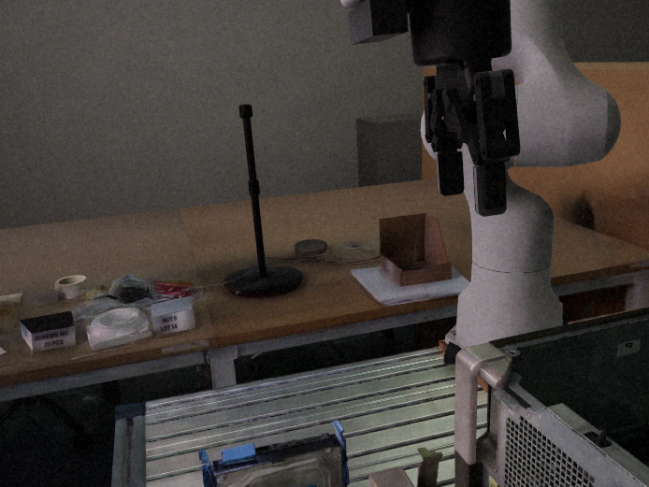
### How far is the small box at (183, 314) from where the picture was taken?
About 1.27 m from the camera.

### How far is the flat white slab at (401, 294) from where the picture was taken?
About 1.38 m from the camera.

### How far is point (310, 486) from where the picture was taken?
About 0.49 m from the camera.

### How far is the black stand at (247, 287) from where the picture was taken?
About 1.45 m from the camera.

